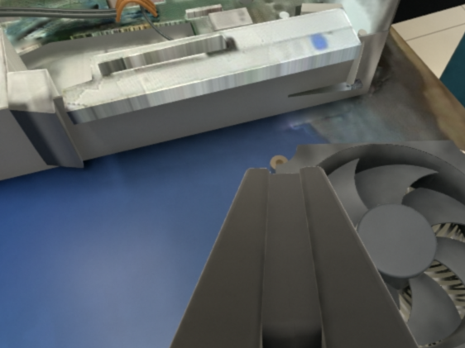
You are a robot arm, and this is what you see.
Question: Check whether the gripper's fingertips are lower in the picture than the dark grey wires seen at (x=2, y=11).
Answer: yes

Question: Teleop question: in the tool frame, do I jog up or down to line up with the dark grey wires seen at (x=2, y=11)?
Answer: up

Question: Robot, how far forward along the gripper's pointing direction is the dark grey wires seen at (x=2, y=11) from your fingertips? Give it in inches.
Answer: 5.5

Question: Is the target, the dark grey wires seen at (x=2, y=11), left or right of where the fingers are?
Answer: left

